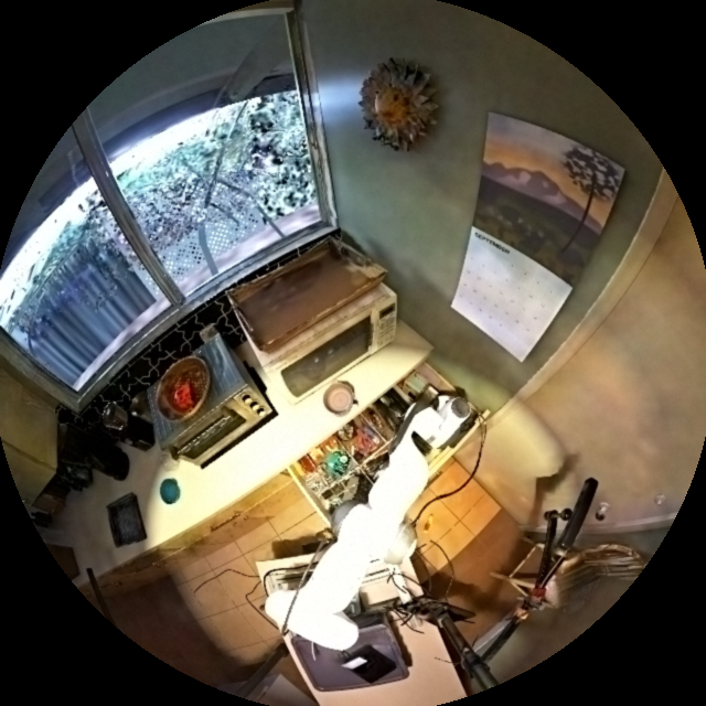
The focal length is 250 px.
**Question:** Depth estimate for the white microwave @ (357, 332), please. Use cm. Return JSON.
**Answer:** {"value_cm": 87.3}

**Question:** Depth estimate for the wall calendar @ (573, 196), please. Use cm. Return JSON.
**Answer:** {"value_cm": 28.3}

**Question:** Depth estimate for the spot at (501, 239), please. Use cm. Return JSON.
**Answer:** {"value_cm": 50.1}

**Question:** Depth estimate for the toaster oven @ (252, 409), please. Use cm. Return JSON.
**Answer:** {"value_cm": 84.2}

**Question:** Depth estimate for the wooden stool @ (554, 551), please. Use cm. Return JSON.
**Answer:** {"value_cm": 78.3}

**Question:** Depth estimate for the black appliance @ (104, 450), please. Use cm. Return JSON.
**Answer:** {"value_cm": 71.2}

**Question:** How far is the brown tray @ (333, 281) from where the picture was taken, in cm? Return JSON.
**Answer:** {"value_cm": 90.8}

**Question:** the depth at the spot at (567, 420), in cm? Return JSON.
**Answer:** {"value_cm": 60.6}

